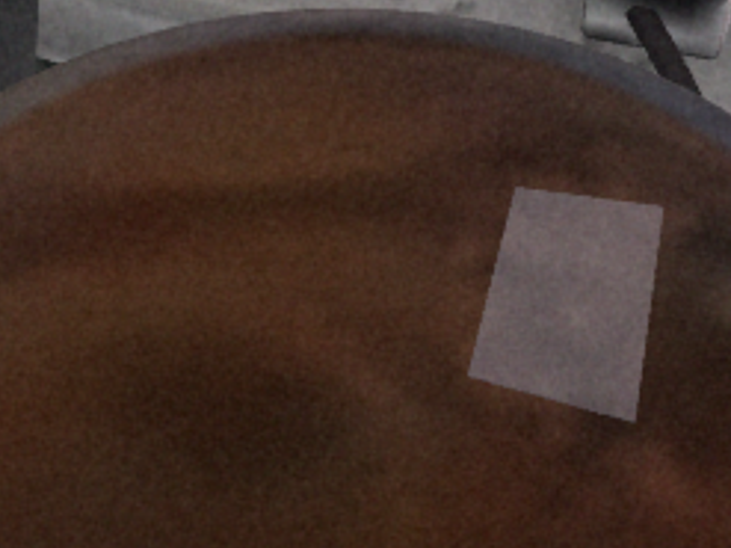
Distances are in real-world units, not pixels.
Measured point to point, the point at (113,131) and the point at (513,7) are two hundred forty-four millimetres apart.
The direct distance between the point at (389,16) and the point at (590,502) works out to fifty-two millimetres.
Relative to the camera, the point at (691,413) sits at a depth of one hundred twenty-seven millimetres.
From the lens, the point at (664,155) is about one hundred forty-six millimetres away.
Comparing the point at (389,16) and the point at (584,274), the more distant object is the point at (389,16).
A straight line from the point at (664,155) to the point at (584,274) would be fifteen millimetres long.
